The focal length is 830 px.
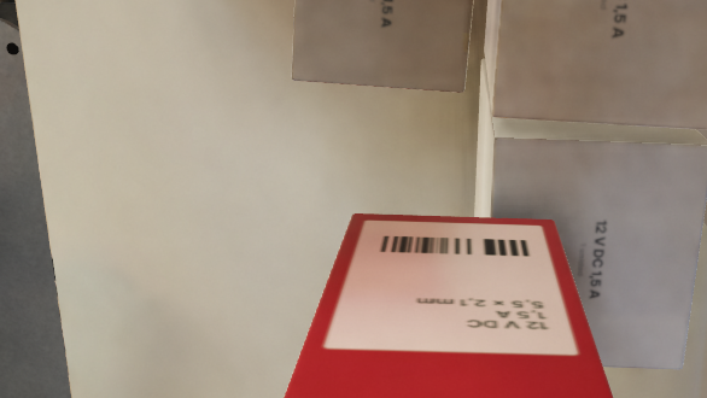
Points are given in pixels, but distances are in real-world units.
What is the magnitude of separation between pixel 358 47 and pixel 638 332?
0.124 metres

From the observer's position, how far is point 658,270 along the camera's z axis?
241 mm

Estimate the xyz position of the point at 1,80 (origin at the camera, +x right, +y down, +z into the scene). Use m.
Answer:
(-0.361, -0.123, 0.913)

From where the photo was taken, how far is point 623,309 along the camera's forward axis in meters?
0.246

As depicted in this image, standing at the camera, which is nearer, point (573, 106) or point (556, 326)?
point (556, 326)

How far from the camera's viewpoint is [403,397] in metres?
0.140

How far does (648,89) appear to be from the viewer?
8.79 inches

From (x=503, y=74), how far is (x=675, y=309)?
0.297 feet

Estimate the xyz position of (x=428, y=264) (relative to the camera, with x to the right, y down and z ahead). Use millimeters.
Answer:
(18, 16, 195)

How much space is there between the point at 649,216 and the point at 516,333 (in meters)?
0.095

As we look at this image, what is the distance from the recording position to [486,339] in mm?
159

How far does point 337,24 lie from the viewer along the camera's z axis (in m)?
0.259

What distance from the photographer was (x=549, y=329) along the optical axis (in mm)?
162

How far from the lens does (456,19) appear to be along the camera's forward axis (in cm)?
25.4

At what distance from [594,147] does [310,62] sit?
92 millimetres

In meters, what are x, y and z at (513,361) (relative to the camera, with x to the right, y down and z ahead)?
(0.030, 0.030, 0.151)

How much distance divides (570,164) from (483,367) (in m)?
0.101

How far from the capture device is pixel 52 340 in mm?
1004

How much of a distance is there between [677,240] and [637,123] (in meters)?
0.039
